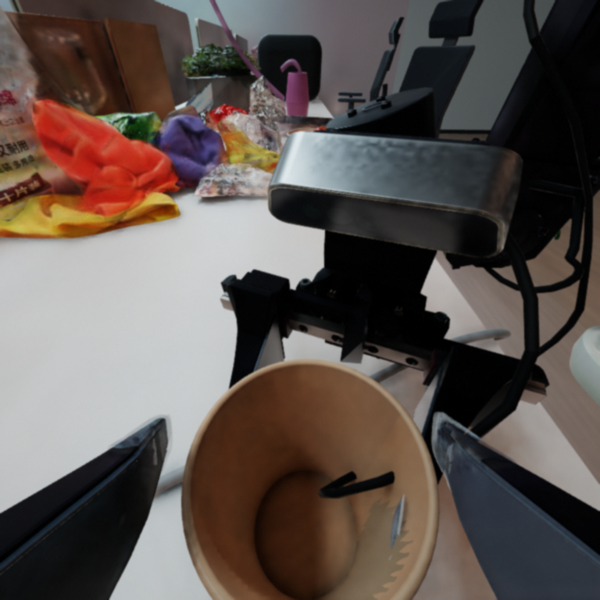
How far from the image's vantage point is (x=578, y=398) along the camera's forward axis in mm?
1039

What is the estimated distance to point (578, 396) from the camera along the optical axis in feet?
3.423

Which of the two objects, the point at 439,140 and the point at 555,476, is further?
the point at 555,476

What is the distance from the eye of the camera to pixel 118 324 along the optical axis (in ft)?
0.884

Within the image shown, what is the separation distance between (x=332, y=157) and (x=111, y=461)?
99 mm

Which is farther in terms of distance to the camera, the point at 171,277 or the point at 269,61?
the point at 269,61

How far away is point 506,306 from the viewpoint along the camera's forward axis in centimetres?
141.8

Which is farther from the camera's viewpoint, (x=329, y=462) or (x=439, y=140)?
(x=329, y=462)

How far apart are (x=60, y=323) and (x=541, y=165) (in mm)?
392

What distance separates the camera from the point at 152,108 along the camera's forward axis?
2.940 ft

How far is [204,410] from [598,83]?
28.9cm

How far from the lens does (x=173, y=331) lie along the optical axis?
264 millimetres

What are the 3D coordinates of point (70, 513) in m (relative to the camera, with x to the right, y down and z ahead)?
(-0.041, 0.038, 0.050)

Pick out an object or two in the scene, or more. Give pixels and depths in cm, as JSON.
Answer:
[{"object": "tall brown box", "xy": [145, 69], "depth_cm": 84.5}, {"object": "tan paper cup", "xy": [371, 550], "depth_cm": 11.2}, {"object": "coral cloth", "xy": [116, 158], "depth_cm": 46.7}, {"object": "grey cable", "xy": [460, 339], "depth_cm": 23.1}]

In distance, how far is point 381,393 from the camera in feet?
0.346

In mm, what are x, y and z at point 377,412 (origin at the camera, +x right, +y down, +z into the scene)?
(31, 45, 111)

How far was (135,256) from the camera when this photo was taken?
36.0 centimetres

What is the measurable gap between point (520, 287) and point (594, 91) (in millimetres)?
121
